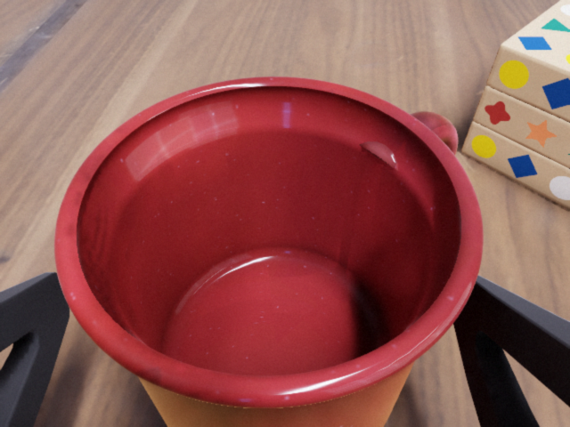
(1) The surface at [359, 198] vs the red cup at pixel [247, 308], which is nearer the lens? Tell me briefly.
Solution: the surface at [359, 198]
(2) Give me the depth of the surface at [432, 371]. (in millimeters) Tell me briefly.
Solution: 154 millimetres, roughly.
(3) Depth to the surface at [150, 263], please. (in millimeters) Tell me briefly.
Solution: 135 millimetres, roughly.
